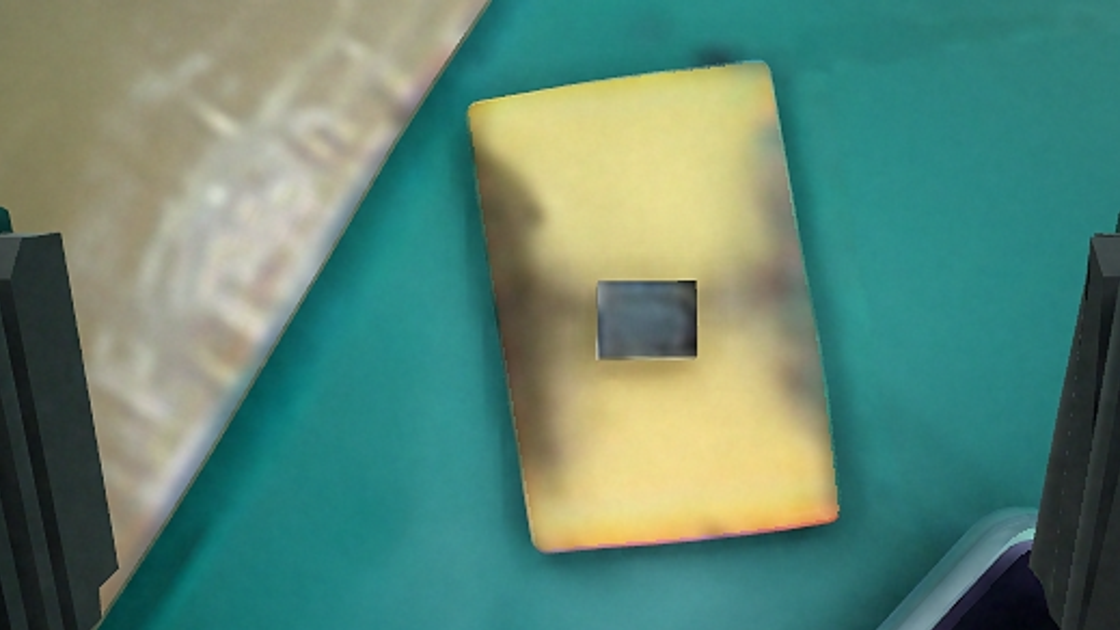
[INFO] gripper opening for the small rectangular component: 0.013 m
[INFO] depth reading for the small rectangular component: 0.171 m
